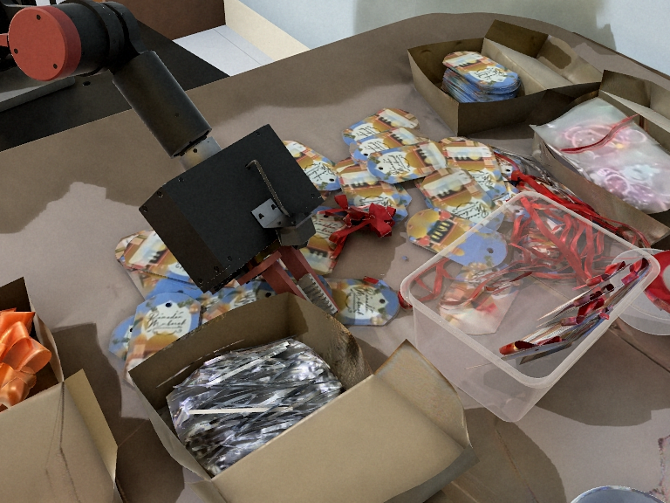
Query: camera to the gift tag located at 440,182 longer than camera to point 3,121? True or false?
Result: false
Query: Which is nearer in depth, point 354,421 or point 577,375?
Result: That would be point 354,421.
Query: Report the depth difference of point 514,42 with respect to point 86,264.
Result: Roughly 287 millimetres farther from the camera.
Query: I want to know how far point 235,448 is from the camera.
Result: About 566 millimetres.
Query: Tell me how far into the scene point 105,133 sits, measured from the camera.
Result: About 883 millimetres.
